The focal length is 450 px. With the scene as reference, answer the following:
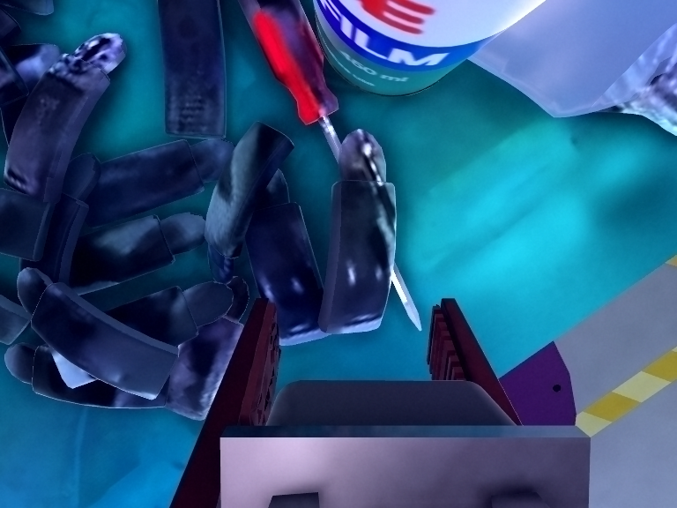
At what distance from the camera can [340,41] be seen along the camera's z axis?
0.466 feet

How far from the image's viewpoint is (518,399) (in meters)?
0.693

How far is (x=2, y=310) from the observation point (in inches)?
7.79

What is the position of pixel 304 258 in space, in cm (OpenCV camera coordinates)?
(-1.5, 0.2, 19.4)

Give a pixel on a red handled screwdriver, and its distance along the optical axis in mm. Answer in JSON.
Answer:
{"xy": [275, 36], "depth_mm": 173}

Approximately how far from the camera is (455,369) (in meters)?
0.106

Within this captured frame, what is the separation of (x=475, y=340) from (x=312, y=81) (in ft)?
0.398

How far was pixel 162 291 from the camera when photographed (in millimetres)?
191

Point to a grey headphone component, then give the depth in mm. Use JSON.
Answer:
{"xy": [364, 160], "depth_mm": 188}

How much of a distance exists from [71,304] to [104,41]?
0.349ft

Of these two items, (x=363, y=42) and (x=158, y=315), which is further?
(x=158, y=315)

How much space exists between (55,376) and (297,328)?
4.23 inches

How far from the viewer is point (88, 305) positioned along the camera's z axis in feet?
0.582

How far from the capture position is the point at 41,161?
6.82 inches

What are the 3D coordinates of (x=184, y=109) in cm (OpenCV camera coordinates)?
(-6.5, -6.1, 19.2)

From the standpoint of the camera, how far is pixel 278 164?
0.603ft

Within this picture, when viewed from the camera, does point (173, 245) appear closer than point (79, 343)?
No

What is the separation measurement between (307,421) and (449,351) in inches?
3.13

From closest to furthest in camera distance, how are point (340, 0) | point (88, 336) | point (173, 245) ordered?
point (340, 0) → point (88, 336) → point (173, 245)
